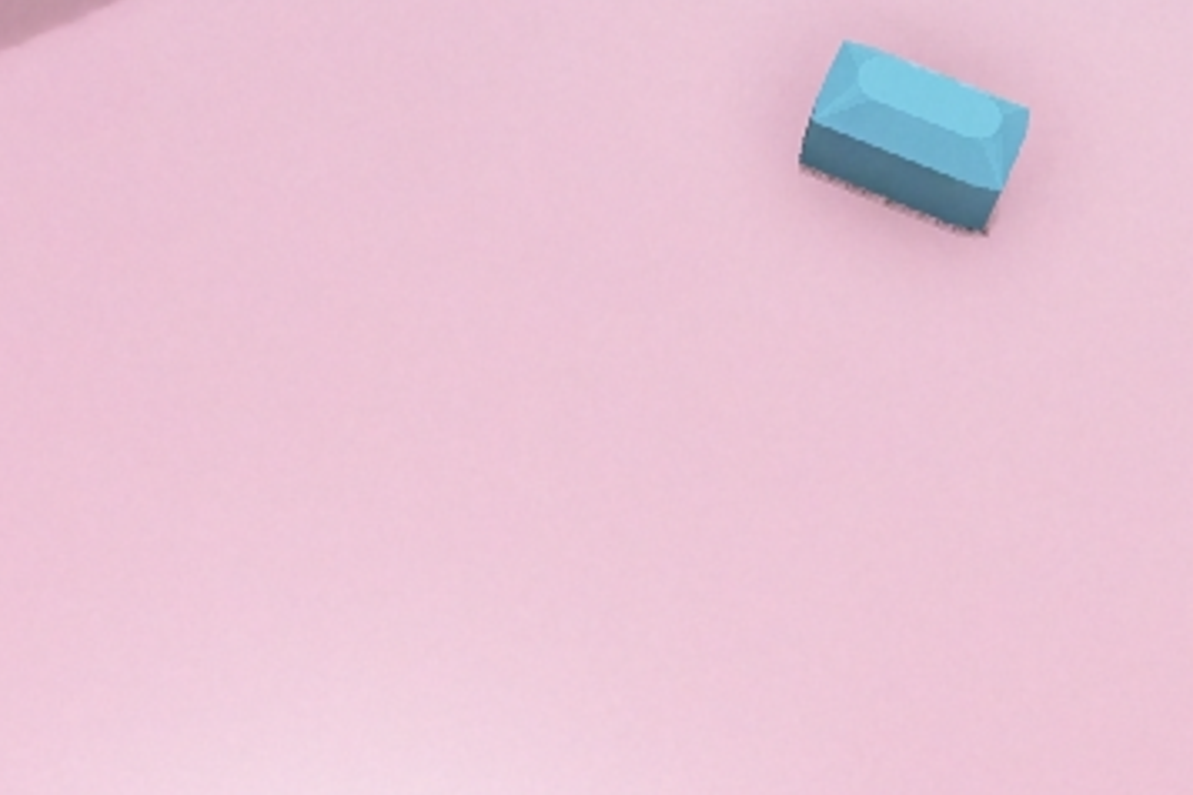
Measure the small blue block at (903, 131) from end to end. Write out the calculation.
Physical span ≈ 1.5 cm
Edge pixels: (817, 97), (1008, 173)
Apparent span = √((1008 − 817)² + (173 − 97)²) = 206 px
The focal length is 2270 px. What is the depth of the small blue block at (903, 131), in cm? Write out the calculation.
Distance = focal length × physical span ÷ apparent span = 2270 × 1.5 ÷ 206 = 16.5 cm
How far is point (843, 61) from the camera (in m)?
0.165
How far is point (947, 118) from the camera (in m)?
0.162
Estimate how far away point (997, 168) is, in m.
0.162
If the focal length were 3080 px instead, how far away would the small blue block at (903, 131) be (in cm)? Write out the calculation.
Distance = focal length × physical span ÷ apparent span = 3080 × 1.5 ÷ 206 = 22.4 cm
